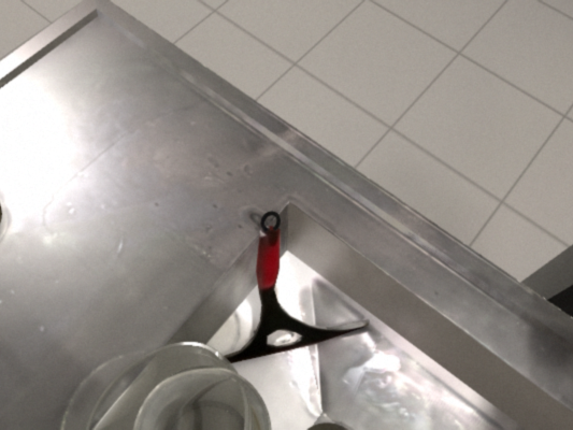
Seen from the camera, the black squeegee at (x=271, y=255) lies at a depth of 0.711 metres.
The real-world distance between the black squeegee at (x=271, y=255) and the surface at (x=140, y=249) is approximately 0.174 metres.
From the camera's viewpoint, the farther of the surface at (x=478, y=390) and the surface at (x=545, y=333) is the surface at (x=478, y=390).
Going straight from the surface at (x=545, y=333) to the surface at (x=478, y=390) covers 0.173 metres.
Looking through the camera, the surface at (x=60, y=376) is about 0.620 metres away.
Judging by eye, the surface at (x=140, y=249) is 0.688 metres from the camera.
The camera sees the surface at (x=49, y=86) at a depth of 0.797 metres.
In camera coordinates, the surface at (x=187, y=97) has a depth of 0.790 metres.
